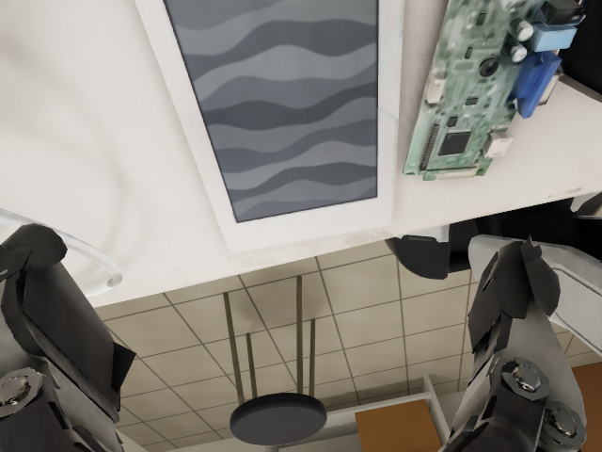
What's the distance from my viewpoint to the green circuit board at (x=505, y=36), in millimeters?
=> About 170 millimeters.
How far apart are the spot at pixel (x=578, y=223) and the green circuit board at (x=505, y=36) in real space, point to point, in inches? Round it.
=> About 33 inches.
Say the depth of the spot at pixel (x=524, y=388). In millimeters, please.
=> About 74 millimeters.
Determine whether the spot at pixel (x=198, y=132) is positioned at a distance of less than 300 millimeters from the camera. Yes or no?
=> Yes.
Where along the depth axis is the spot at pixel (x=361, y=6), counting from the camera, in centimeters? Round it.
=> About 16 centimeters.
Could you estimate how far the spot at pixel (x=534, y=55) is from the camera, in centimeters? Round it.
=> About 18 centimeters.
